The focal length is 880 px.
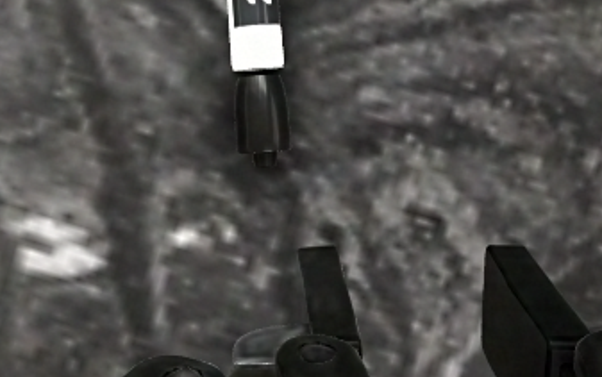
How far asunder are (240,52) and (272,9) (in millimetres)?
15

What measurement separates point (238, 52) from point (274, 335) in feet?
0.42

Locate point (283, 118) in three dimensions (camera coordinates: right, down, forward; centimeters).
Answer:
(-0.5, -2.0, 25.3)

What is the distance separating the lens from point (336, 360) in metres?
0.12

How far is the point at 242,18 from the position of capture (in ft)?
0.81

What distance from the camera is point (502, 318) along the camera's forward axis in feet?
0.51

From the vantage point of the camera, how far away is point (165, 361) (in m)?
0.12

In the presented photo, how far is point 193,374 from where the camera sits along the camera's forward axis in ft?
0.38

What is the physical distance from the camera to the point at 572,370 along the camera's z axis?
130 millimetres

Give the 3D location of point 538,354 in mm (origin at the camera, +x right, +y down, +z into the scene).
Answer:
(35, 25, 137)

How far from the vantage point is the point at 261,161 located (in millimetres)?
255

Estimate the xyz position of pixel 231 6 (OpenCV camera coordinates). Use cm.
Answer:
(-2.0, -5.2, 25.1)

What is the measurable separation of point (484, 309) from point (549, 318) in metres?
0.03

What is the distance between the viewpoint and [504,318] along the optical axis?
0.15 meters

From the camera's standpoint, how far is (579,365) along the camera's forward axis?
12.3cm

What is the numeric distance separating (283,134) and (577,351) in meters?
0.14
